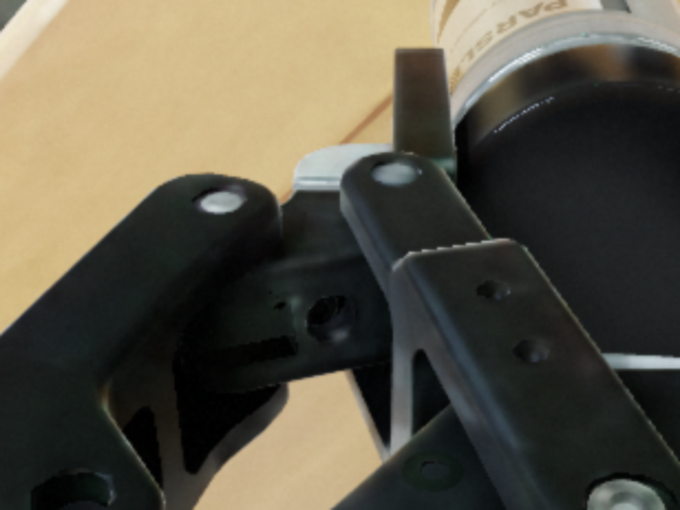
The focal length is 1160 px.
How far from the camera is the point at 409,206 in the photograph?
0.388 ft

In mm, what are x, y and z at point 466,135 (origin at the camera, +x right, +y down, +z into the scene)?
(16, -15, 144)

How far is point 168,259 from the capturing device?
11.1cm

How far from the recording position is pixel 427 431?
94 millimetres

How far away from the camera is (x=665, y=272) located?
0.479 ft

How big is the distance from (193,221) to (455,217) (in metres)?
0.026

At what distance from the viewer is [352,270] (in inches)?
4.83

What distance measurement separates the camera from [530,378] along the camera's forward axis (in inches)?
3.45

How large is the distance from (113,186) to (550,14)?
0.204 meters

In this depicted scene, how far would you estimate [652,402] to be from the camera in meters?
0.095

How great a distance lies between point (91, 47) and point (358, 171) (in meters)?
0.209

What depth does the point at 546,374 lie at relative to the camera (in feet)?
0.289

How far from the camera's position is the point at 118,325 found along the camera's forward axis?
0.101m

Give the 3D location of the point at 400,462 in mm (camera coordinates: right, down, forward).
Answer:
(5, 16, 90)

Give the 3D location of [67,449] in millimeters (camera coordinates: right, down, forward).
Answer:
(-20, 15, 88)
